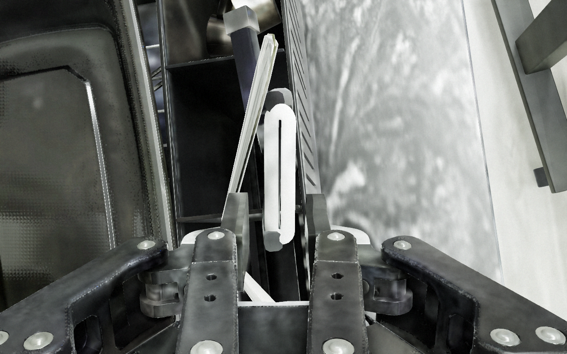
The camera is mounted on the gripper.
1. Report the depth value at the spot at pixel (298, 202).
37.1 centimeters.
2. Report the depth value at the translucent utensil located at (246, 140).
19.3 centimeters.
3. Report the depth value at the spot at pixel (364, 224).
37.8 centimeters.
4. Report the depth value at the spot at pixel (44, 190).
27.9 centimeters.
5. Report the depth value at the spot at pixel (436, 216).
37.2 centimeters.
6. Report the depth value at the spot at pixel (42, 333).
11.0 centimeters.
